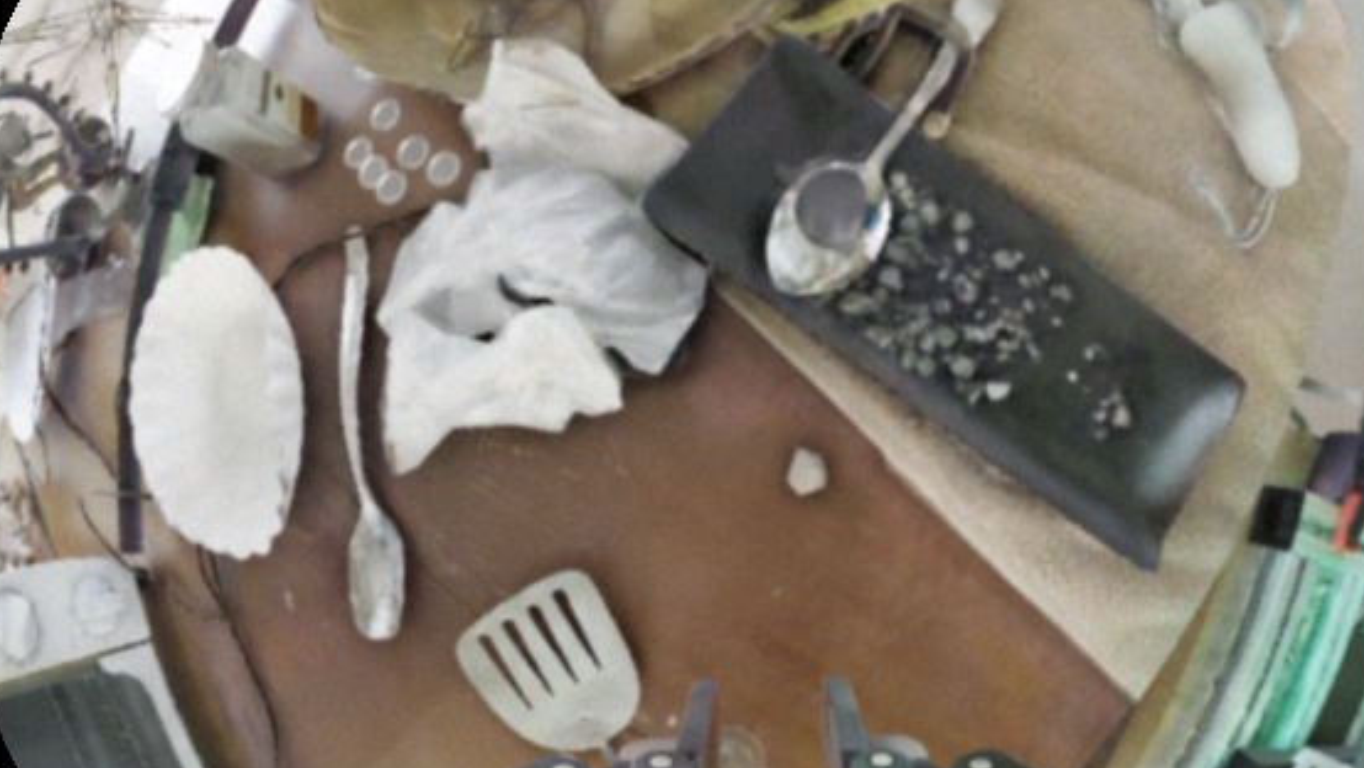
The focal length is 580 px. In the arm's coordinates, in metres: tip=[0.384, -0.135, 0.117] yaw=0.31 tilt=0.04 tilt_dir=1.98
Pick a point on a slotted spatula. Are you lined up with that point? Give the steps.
Slotted spatula: pixel (606, 690)
Going straight down, the gripper lands at: (772, 601)
Gap right in the image ~ -0.074 m
Gap up in the image ~ -0.044 m
Image right, in the arm's axes = (cos(yaw), sin(yaw)) = (cos(0.31), sin(0.31)) = (0.952, 0.305)
Image up, in the arm's axes = (-sin(yaw), cos(yaw)) = (-0.305, 0.952)
Move = gap right * image right + gap up * image up = -0.074 * (0.952, 0.305) + (-0.044) * (-0.305, 0.952) = (-0.057, -0.064) m
Target = tip + move = (0.384, -0.135) + (-0.057, -0.064) = (0.327, -0.199) m
Length of the move = sqrt((-0.057)**2 + (-0.064)**2) = 0.086 m
Lined up (within 0.02 m)? 0.086 >= 0.02, so no
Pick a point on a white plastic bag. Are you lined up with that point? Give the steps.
White plastic bag: pixel (569, 247)
Going straight down, the gripper lands at: (772, 601)
Gap right in the image ~ -0.078 m
Gap up in the image ~ 0.145 m
Image right, in the arm's axes = (cos(yaw), sin(yaw)) = (cos(0.31), sin(0.31)) = (0.952, 0.305)
Image up, in the arm's axes = (-sin(yaw), cos(yaw)) = (-0.305, 0.952)
Move = gap right * image right + gap up * image up = -0.078 * (0.952, 0.305) + 0.145 * (-0.305, 0.952) = (-0.118, 0.114) m
Target = tip + move = (0.384, -0.135) + (-0.118, 0.114) = (0.266, -0.021) m
Length of the move = sqrt((-0.118)**2 + 0.114**2) = 0.164 m
Lined up (within 0.02 m)? 0.164 >= 0.02, so no
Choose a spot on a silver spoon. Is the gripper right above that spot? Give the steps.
Silver spoon: pixel (835, 267)
Going straight down, the gripper lands at: (772, 601)
Gap right in the image ~ 0.026 m
Gap up in the image ~ 0.140 m
Image right, in the arm's axes = (cos(yaw), sin(yaw)) = (cos(0.31), sin(0.31)) = (0.952, 0.305)
Image up, in the arm's axes = (-sin(yaw), cos(yaw)) = (-0.305, 0.952)
Move = gap right * image right + gap up * image up = 0.026 * (0.952, 0.305) + 0.140 * (-0.305, 0.952) = (-0.018, 0.141) m
Target = tip + move = (0.384, -0.135) + (-0.018, 0.141) = (0.366, 0.006) m
Length of the move = sqrt((-0.018)**2 + 0.141**2) = 0.142 m
Lined up (within 0.02 m)? 0.142 >= 0.02, so no
